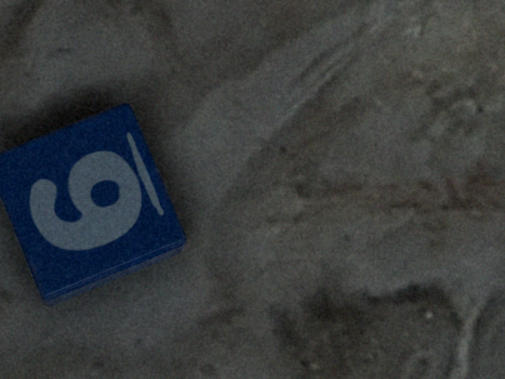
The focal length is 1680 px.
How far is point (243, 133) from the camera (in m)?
0.315
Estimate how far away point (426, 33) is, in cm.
32.0
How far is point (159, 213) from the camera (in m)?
0.297
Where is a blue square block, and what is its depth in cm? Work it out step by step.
Pixel: (104, 179)
Opposite edges: (56, 128), (118, 278)
Apparent size = √((118 - 56)² + (278 - 128)²) = 162 px
Physical size ≈ 2.9 cm
Distance from the camera = focal length × physical size / apparent size = 1680 × 2.9 / 162 = 30.1 cm
